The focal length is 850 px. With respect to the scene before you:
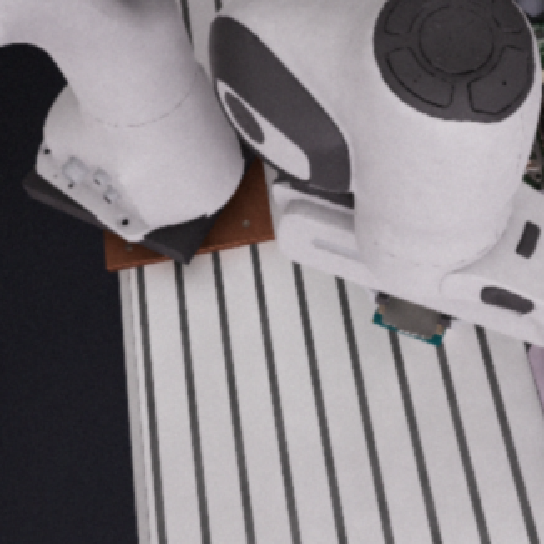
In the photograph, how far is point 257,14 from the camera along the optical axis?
0.42 m

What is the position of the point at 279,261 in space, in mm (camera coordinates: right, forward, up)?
(8, 863, 9)

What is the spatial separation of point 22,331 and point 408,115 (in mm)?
1552

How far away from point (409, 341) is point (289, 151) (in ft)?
1.33

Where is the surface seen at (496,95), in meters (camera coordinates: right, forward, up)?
(0.094, 0.361, 0.072)

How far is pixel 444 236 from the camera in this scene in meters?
0.44

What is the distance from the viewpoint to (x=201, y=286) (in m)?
0.86

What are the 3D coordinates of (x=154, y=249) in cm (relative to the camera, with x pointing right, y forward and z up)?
(-12.0, 87.3, 2.1)

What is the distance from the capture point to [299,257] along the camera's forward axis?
1.945 ft

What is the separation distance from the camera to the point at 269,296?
846mm

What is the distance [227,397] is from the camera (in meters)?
0.80

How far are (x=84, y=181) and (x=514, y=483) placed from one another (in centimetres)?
52.2

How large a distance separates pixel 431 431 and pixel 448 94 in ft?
1.51

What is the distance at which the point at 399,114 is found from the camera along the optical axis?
36.5 centimetres

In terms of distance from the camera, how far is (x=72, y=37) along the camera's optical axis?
630 millimetres

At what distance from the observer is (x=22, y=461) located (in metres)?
1.65

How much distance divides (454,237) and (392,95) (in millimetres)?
108

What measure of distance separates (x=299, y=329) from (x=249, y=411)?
0.312ft
